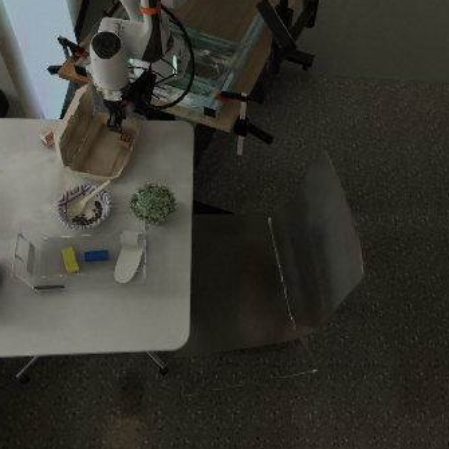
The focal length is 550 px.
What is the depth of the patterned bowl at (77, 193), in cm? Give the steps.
True size: about 11.3 cm
Opposite edges: (56, 206), (92, 185)
Size in the image = sqrt((92 - 56)^2 + (206 - 185)^2) = 42 px
Depth = focal length * true size / size in the image = 550 * 11.3 / 42 = 148.0 cm
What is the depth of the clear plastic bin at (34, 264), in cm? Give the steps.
True size: about 33.9 cm
Opposite edges: (14, 252), (148, 244)
Size in the image = sqrt((148 - 14)^2 + (252 - 244)^2) = 134 px
Depth = focal length * true size / size in the image = 550 * 33.9 / 134 = 139.1 cm
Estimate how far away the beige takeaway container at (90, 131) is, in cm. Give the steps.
True size: about 21.7 cm
Opposite edges: (63, 118), (131, 152)
Size in the image = sqrt((131 - 63)^2 + (152 - 118)^2) = 76 px
Depth = focal length * true size / size in the image = 550 * 21.7 / 76 = 157.0 cm
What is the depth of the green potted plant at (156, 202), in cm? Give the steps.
True size: about 11.1 cm
Opposite edges: (142, 188), (169, 215)
Size in the image = sqrt((169 - 142)^2 + (215 - 188)^2) = 38 px
Depth = focal length * true size / size in the image = 550 * 11.1 / 38 = 160.7 cm
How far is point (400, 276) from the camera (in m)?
2.406
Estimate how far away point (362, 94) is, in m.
2.980
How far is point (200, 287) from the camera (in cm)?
180.1
